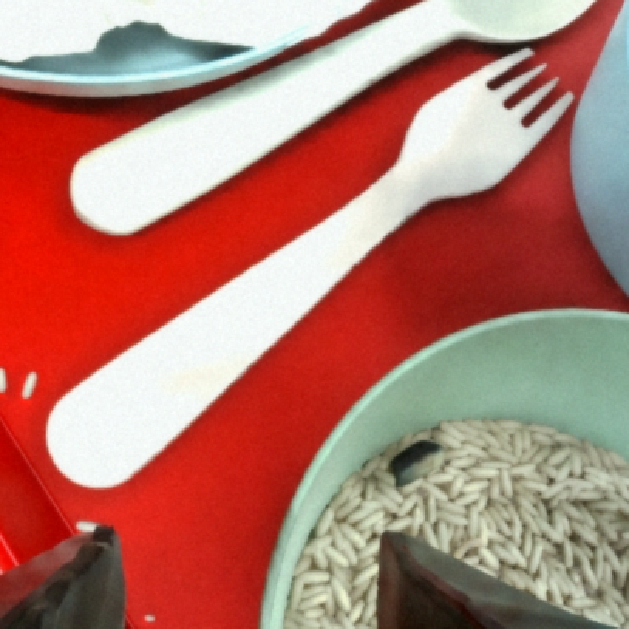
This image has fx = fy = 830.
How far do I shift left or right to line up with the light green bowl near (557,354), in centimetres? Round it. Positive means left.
-6
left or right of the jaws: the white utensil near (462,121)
right
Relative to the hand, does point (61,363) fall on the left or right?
left
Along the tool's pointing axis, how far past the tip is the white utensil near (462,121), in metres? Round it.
0.12
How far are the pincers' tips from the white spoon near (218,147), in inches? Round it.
5
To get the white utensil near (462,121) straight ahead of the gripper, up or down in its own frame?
up
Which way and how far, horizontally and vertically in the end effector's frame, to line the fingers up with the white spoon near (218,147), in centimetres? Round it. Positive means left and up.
(1, 4)
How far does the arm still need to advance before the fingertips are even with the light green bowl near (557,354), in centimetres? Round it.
6
